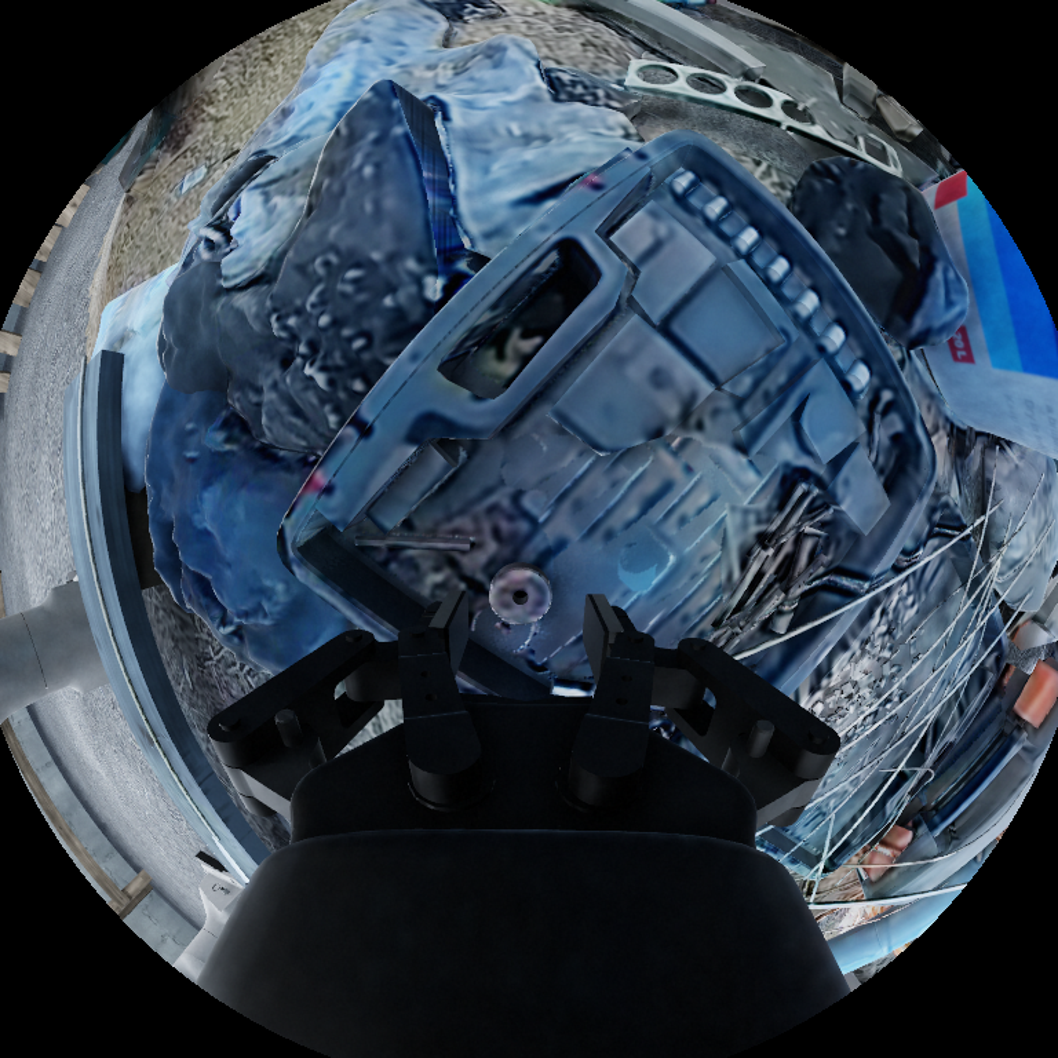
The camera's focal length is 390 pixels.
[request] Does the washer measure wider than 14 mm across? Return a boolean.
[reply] True
